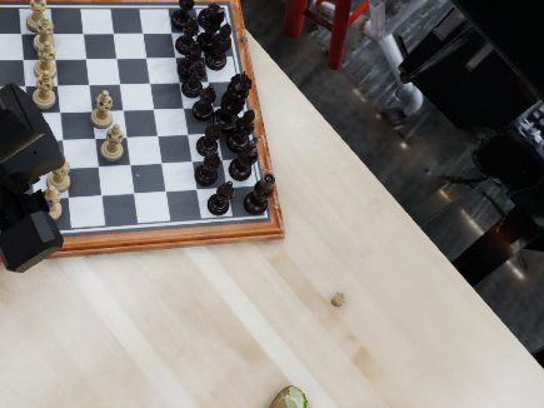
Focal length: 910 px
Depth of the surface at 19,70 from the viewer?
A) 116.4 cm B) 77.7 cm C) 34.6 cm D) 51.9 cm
A)

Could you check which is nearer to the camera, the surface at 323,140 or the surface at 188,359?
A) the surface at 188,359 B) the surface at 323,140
A)

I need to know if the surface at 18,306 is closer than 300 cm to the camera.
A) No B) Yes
B)

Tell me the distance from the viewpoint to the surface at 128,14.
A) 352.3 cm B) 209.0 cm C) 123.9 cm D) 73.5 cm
C)

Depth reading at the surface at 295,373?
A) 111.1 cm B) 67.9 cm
A)

